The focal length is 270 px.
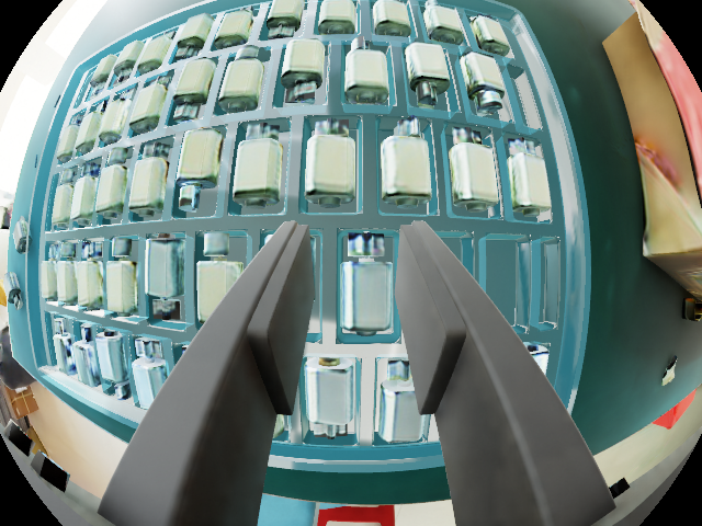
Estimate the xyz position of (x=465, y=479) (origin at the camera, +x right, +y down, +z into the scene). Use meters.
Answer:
(0.016, 0.029, 0.026)

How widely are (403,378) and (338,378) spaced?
0.087 feet

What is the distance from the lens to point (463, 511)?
0.93 inches

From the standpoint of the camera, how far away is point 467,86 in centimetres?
10.6

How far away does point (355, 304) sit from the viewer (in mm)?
95

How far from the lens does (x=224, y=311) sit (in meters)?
0.035

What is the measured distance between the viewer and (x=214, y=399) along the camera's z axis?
23 millimetres

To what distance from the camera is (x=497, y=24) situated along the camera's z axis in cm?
9.9

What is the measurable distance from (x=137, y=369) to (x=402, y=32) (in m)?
0.220

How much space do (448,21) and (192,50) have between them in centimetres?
15.1

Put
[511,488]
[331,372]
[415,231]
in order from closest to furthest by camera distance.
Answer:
1. [511,488]
2. [415,231]
3. [331,372]

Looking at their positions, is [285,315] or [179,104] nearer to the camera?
[285,315]

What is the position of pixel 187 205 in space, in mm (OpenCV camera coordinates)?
(-69, -24, 97)

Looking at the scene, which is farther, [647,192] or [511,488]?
[647,192]

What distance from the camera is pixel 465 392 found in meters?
0.031

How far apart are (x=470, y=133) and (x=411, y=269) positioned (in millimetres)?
86

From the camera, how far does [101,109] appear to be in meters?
0.104

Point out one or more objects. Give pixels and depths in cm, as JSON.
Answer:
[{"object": "bare motor", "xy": [339, 410], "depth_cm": 9.4}]
